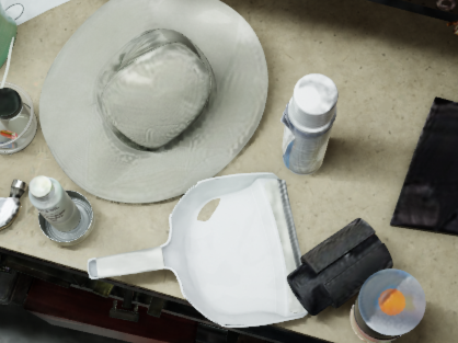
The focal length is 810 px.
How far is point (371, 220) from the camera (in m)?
1.338
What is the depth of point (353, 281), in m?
1.220
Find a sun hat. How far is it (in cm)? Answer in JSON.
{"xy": [172, 125], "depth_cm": 129.3}
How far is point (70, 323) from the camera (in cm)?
183.8
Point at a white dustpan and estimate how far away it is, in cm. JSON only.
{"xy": [248, 216], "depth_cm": 133.3}
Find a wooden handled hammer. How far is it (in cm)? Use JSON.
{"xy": [8, 210], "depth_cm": 130.4}
